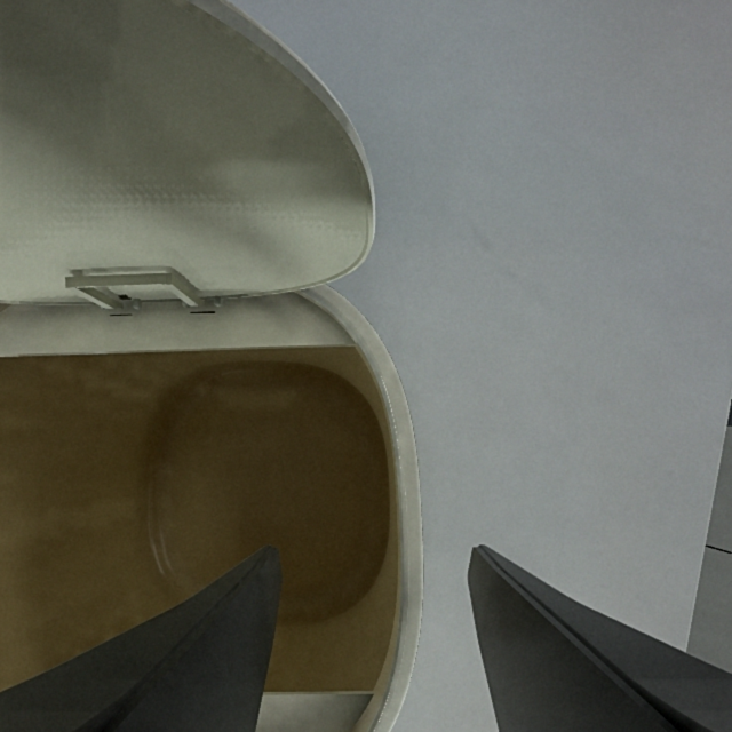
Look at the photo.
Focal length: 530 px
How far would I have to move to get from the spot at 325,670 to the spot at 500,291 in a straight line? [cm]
19.4
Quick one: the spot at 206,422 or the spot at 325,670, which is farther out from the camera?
spot at 206,422
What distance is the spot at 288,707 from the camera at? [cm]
12.9
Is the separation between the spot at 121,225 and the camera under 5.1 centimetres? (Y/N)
N
